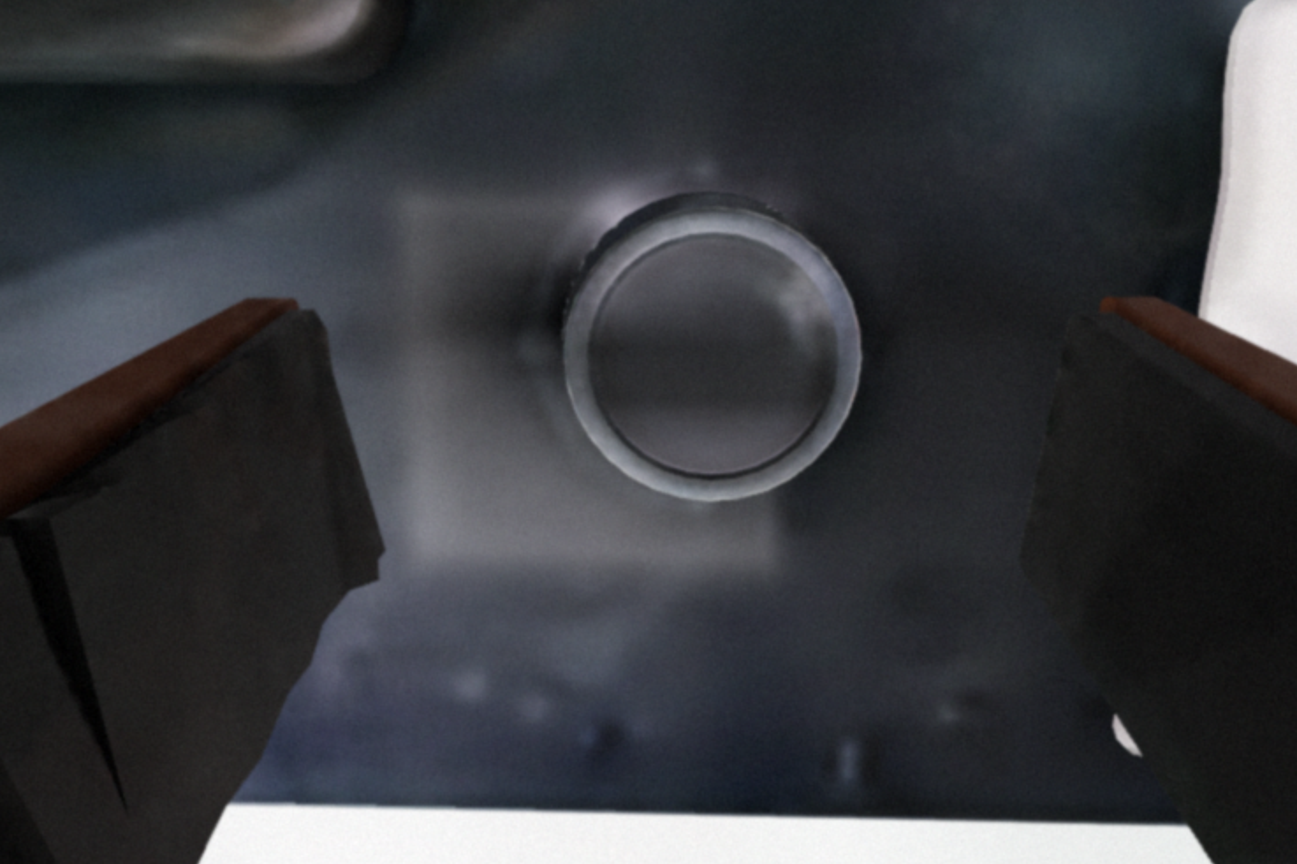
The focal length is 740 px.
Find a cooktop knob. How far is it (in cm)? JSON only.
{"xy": [674, 340], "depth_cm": 10.4}
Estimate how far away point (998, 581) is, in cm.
13.4
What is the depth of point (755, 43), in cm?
12.3
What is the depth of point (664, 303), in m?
0.10
